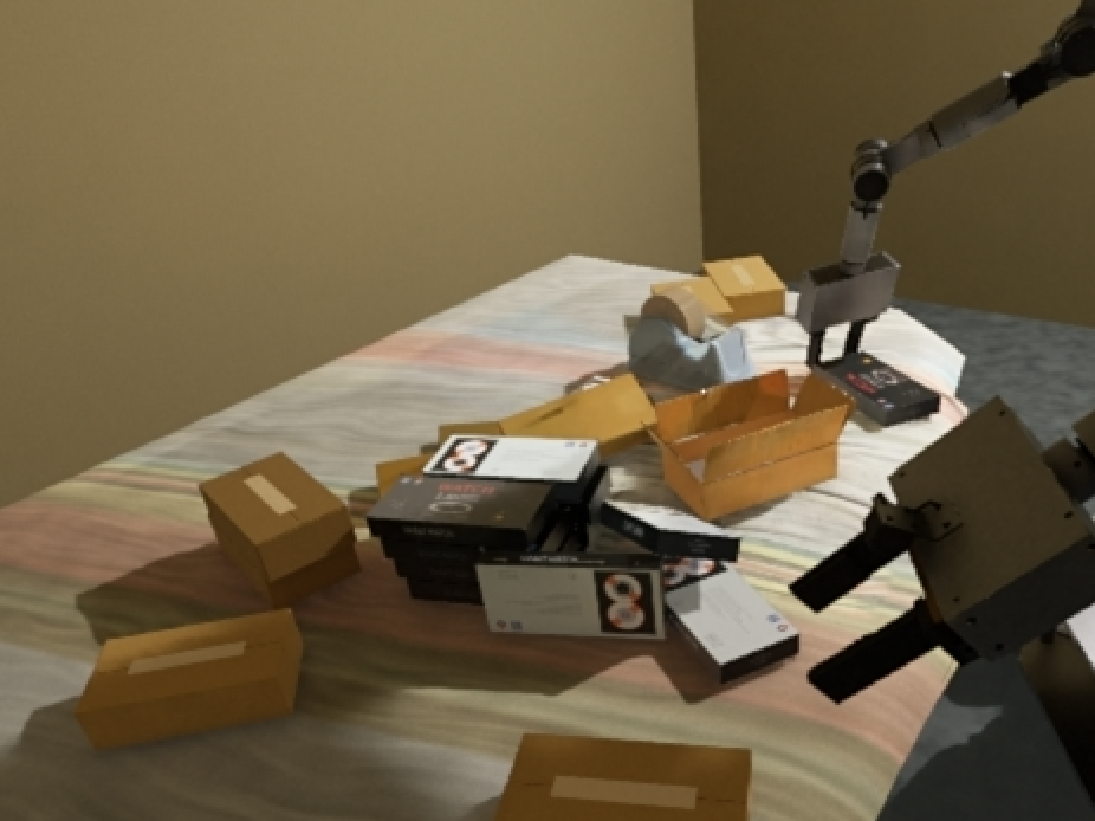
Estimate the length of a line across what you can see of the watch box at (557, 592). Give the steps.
Actual span: about 20.2 cm
Edge pixels: (482, 589), (666, 597)
Span in pixels = sqrt((666 - 482)^2 + (597 - 589)^2) = 184 px
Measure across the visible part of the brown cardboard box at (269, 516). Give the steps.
Actual span: about 14.2 cm
Edge pixels: (227, 536), (330, 489)
Span in pixels = sqrt((330 - 227)^2 + (536 - 489)^2) = 113 px
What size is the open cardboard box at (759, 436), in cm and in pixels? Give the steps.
Actual span: about 26.0 cm
Edge pixels: (664, 467), (856, 405)
Span in pixels = sqrt((856 - 664)^2 + (467 - 405)^2) = 202 px
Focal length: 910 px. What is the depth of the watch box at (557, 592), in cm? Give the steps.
Distance from the camera = focal length * actual span / span in pixels = 910 * 20.2 / 184 = 99.9 cm
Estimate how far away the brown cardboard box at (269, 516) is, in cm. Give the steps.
Distance from the camera = focal length * actual span / span in pixels = 910 * 14.2 / 113 = 114.4 cm
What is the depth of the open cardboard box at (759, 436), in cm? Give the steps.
Distance from the camera = focal length * actual span / span in pixels = 910 * 26.0 / 202 = 117.1 cm
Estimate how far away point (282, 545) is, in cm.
105.4
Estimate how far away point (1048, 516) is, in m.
0.468
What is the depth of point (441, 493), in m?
1.074
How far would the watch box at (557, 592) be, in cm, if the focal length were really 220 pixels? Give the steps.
Distance from the camera = focal length * actual span / span in pixels = 220 * 20.2 / 184 = 24.2 cm
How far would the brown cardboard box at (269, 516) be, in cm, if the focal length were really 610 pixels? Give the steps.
Distance from the camera = focal length * actual span / span in pixels = 610 * 14.2 / 113 = 76.7 cm
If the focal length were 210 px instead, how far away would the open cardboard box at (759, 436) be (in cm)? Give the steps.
Distance from the camera = focal length * actual span / span in pixels = 210 * 26.0 / 202 = 27.0 cm
